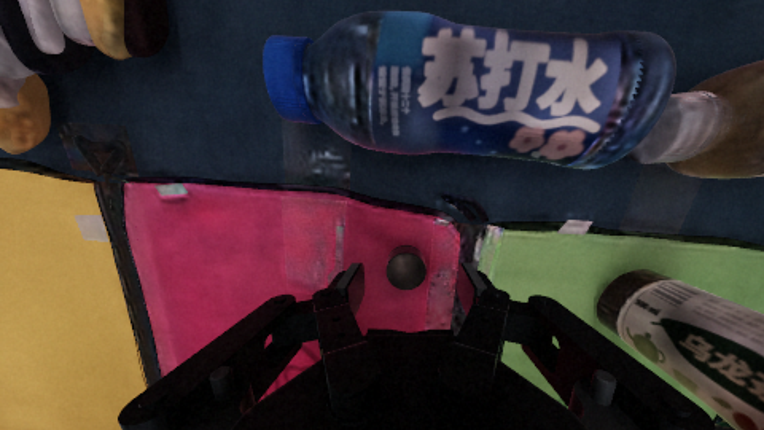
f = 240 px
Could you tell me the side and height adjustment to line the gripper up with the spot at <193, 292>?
7.7 inches left, 1.6 inches down.

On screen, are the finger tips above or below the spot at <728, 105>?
Below.

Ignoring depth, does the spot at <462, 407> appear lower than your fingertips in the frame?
Yep.

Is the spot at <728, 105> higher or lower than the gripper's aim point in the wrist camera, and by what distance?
4.0 inches up.

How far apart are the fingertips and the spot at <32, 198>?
12.3 inches.

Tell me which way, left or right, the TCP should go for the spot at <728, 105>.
Right.

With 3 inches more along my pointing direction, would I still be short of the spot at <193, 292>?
Nope.

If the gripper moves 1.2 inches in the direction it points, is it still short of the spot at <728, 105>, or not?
Nope.

